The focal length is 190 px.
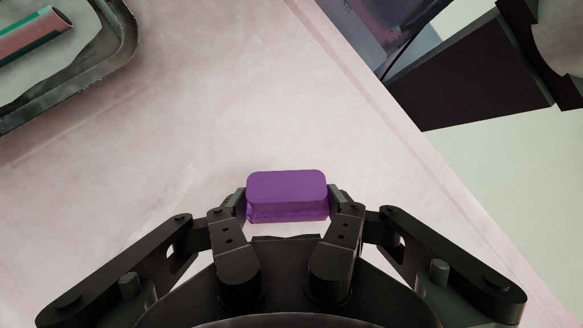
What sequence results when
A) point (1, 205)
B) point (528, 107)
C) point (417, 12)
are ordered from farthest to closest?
1. point (417, 12)
2. point (528, 107)
3. point (1, 205)

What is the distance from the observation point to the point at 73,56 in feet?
0.502

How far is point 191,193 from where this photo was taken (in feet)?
0.602

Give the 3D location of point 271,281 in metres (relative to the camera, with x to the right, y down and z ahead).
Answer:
(-0.007, 0.038, 0.060)

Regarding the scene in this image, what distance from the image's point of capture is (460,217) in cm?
22.7

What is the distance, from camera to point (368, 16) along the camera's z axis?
0.365 metres

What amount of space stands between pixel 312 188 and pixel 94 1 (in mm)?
256

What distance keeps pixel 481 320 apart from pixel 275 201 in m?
0.097

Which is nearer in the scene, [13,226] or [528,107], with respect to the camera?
[13,226]

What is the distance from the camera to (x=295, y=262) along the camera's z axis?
68 millimetres

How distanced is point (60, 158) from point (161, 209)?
9.7cm

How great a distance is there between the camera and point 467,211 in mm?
239

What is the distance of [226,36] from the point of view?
187mm

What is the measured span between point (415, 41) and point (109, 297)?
2.772 feet

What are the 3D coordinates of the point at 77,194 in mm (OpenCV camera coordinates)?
(-195, 28, 170)

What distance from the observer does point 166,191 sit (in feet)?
0.592

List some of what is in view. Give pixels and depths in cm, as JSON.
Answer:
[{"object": "purple block", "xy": [292, 197], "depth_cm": 12.5}]

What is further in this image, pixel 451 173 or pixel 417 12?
pixel 417 12
